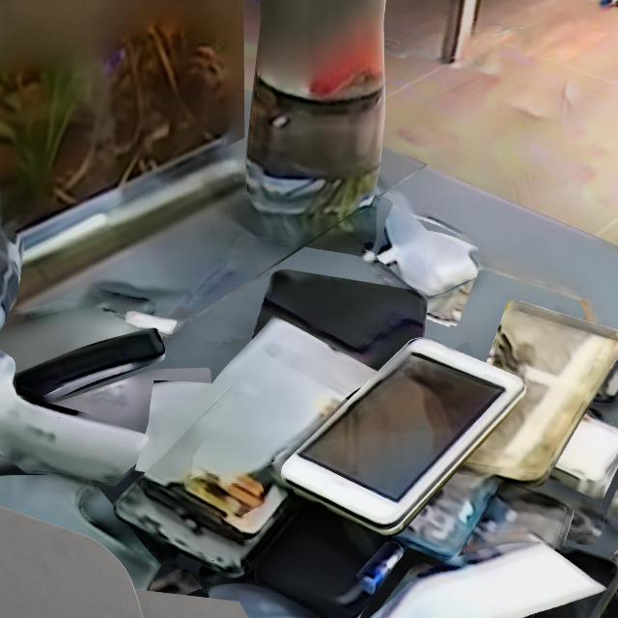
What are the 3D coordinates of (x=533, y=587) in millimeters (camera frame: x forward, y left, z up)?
(654, -111, -138)

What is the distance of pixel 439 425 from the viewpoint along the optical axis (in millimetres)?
739

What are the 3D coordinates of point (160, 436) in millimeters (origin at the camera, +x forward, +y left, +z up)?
(731, 82, -71)

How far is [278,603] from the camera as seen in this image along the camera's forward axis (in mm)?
671

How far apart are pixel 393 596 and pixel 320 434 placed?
10.2 cm

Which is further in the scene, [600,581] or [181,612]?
[600,581]

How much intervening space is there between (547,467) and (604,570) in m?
0.074

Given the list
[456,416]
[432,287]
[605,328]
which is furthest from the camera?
[432,287]

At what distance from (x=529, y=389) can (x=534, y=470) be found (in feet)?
0.224

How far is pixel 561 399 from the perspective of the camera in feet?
2.613

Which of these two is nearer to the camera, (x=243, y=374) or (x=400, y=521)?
(x=400, y=521)

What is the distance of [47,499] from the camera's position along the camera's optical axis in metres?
0.713

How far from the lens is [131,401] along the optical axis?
79.2cm

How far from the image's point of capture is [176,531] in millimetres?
682

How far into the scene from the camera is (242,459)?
2.344ft

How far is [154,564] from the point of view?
67.3cm

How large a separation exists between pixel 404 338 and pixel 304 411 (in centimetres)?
11.4
